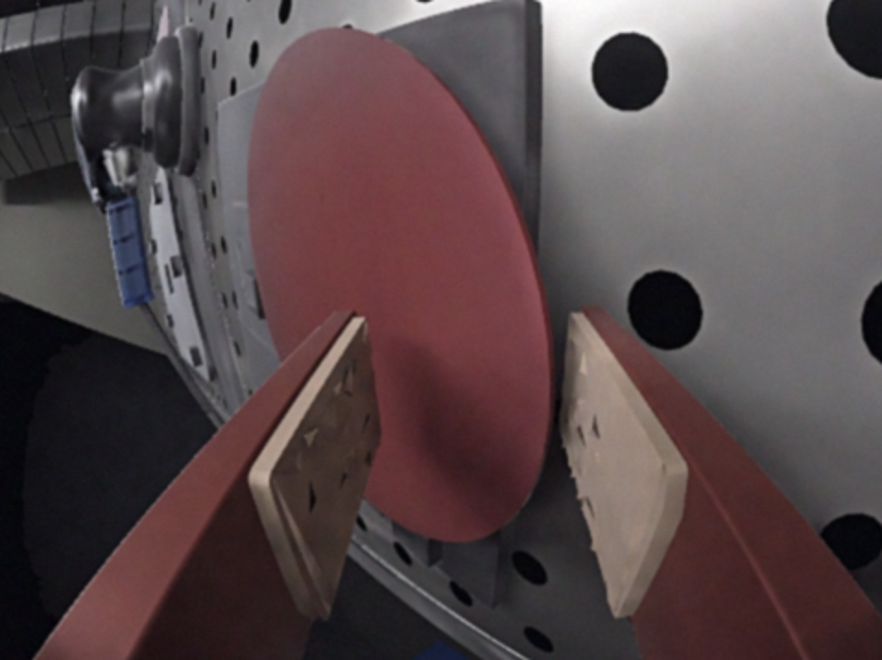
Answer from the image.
<question>In the direction the gripper is pointing, how far off is the red disc at (373,225)? [inches] Tell me briefly.</question>
<answer>Around 0.5 inches to go.</answer>
<question>In the direction the gripper is pointing, how far off is point (242,284)? [inches] Tell me briefly.</question>
<answer>Around 4.8 inches to go.</answer>
<question>In the direction the gripper is pointing, how far off is point (545,181)? [inches] Tell me briefly.</question>
<answer>Around 0.3 inches to go.</answer>
<question>In the direction the gripper is pointing, how far off is point (76,126)? [inches] Tell me briefly.</question>
<answer>Around 5.7 inches to go.</answer>
<question>What's the left-right and up-down distance between where the gripper is pointing and the red disc at (373,225)? [inches] Tell me briefly.</question>
<answer>0.7 inches left and 0.9 inches up to line up with the red disc at (373,225).</answer>
<question>What direction, left or right, puts the gripper in line with point (76,126)? Tell me briefly.</question>
<answer>Left, as far as I can tell.</answer>
<question>From the wrist camera's point of view, how high or low is point (545,181) relative to the gripper's aim? [inches] Tell me briefly.</question>
<answer>Offset is 1.2 inches up.</answer>
